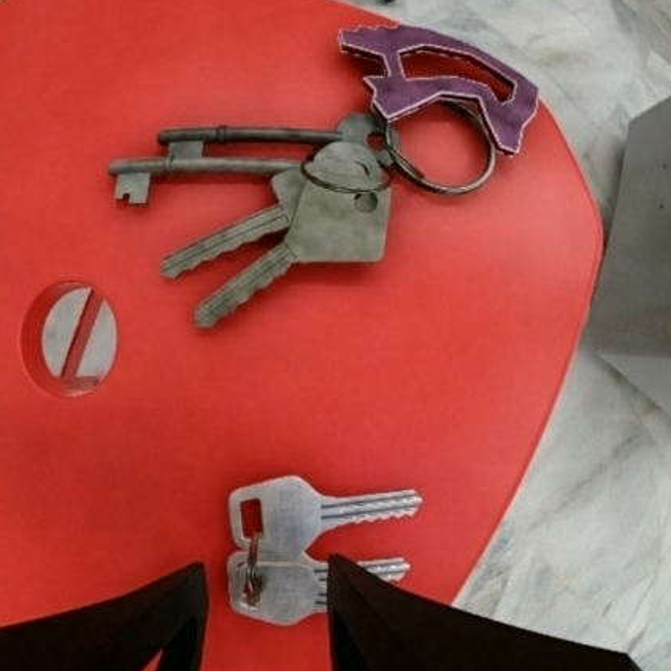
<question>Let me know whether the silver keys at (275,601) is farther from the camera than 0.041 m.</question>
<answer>yes</answer>
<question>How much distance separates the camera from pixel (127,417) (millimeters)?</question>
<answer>95 mm</answer>
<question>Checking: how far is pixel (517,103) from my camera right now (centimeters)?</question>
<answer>10.2 cm</answer>
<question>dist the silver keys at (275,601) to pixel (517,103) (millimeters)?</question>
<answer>159 mm</answer>
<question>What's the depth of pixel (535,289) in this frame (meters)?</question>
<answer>0.110 m</answer>
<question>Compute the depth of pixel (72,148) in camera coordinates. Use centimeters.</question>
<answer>9.5 cm</answer>
